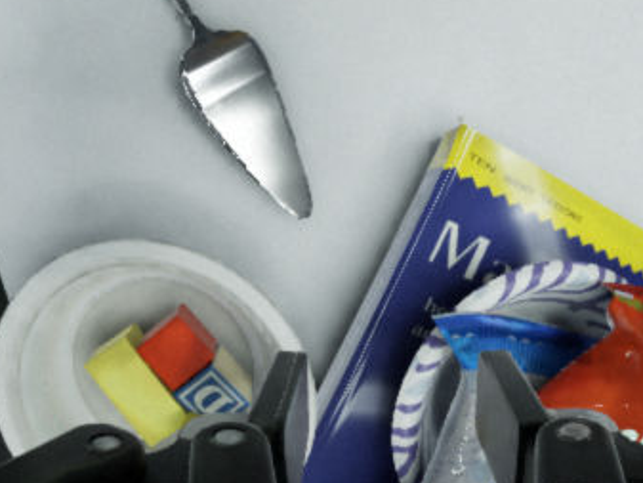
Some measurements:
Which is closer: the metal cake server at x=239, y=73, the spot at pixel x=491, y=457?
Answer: spot at pixel x=491, y=457
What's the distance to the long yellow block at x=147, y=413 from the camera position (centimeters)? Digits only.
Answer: 28
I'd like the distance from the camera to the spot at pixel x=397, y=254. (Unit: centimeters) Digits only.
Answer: 29
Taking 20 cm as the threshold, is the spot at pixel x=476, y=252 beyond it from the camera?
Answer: Yep
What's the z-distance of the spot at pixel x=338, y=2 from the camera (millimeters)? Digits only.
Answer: 302
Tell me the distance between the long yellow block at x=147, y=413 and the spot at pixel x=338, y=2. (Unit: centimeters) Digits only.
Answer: 24
